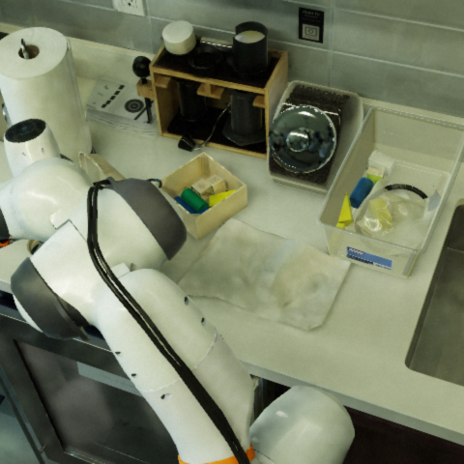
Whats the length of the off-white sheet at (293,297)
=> 0.27 m
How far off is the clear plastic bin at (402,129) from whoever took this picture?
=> 1.74 m
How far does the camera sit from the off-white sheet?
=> 1.62 m
